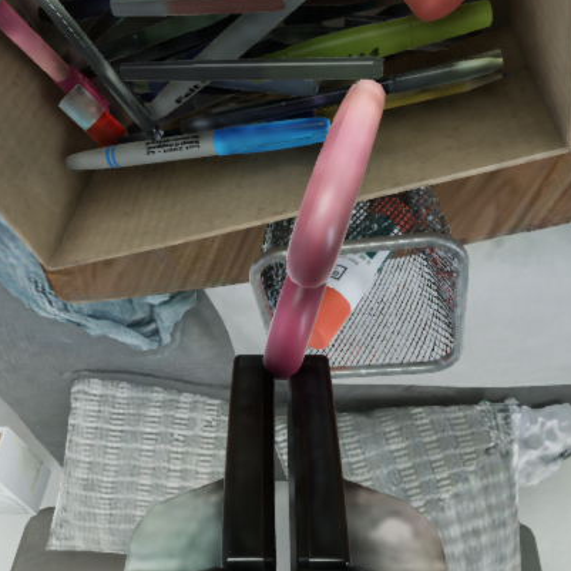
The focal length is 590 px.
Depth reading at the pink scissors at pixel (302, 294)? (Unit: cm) 9.0cm
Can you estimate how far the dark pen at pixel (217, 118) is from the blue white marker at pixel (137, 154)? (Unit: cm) 4.6cm
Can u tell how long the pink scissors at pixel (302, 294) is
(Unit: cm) 4.8cm
